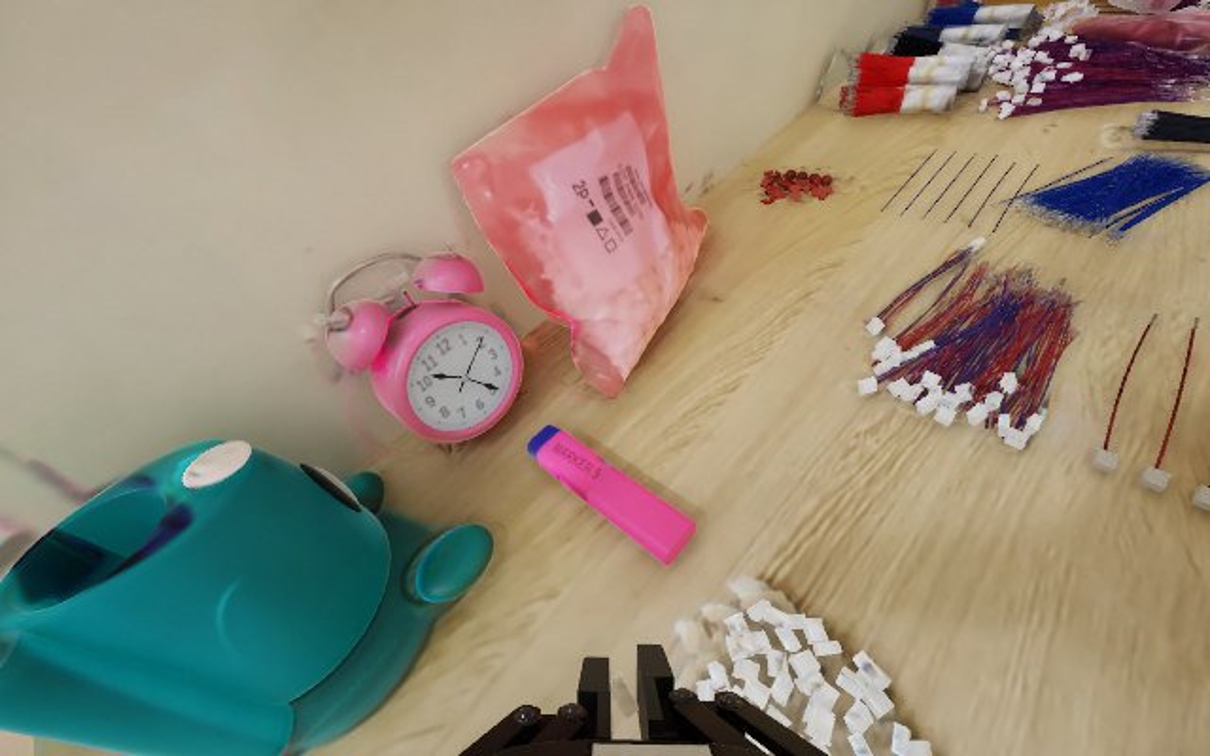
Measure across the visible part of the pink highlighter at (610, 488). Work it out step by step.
Physical size ≈ 2.5 cm
Endpoints: (595, 508), (623, 473)
Size in pixels = √((623 - 595)² + (508 - 473)²) = 45 px
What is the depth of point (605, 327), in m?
0.31
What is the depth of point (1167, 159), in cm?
36.6
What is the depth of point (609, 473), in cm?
26.0
